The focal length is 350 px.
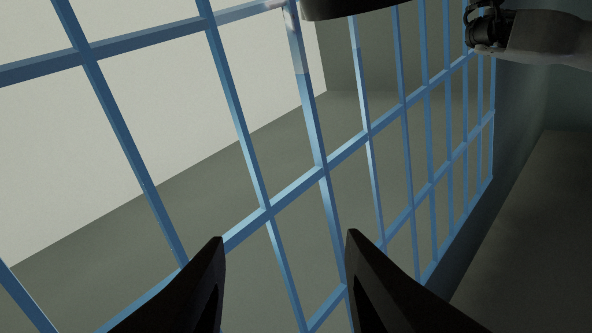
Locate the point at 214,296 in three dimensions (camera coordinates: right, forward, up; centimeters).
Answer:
(-2.4, 10.4, -3.9)

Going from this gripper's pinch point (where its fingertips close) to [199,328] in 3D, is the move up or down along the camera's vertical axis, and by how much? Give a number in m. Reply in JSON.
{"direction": "down", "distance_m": 0.019}

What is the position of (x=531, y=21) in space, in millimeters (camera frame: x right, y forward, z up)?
(480, 712, 296)

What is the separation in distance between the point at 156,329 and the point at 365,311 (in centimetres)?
5.8

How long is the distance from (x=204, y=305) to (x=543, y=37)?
0.860 metres

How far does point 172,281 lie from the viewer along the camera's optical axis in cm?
8.3

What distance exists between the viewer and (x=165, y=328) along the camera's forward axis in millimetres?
66

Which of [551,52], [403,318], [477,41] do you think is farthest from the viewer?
[477,41]

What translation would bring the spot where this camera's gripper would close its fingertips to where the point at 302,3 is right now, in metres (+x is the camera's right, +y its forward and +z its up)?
(0.010, 0.226, 0.186)

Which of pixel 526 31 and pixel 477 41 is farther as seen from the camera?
pixel 477 41

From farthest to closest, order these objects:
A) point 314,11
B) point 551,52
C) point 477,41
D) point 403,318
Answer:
point 477,41 > point 551,52 > point 314,11 > point 403,318

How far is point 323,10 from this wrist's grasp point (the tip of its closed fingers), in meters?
0.266

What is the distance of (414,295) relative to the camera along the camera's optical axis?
0.072m

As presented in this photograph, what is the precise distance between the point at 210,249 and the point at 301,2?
0.305m

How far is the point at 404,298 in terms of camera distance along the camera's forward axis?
71mm

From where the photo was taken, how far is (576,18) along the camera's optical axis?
2.265 ft

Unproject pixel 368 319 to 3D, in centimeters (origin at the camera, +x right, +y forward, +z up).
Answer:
(2.0, 9.8, -4.3)

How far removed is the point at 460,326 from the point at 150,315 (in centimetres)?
5.9

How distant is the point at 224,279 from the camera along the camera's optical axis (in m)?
0.115

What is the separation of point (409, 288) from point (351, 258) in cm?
3.2

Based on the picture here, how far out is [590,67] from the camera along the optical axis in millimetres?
712

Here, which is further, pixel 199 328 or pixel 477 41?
pixel 477 41

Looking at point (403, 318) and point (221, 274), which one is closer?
point (403, 318)

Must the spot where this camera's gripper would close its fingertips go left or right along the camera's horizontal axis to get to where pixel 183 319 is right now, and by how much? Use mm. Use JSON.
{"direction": "left", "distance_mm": 20}

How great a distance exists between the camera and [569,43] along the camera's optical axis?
69.5 cm

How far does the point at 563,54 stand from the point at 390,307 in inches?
33.56

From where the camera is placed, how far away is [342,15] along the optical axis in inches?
12.28
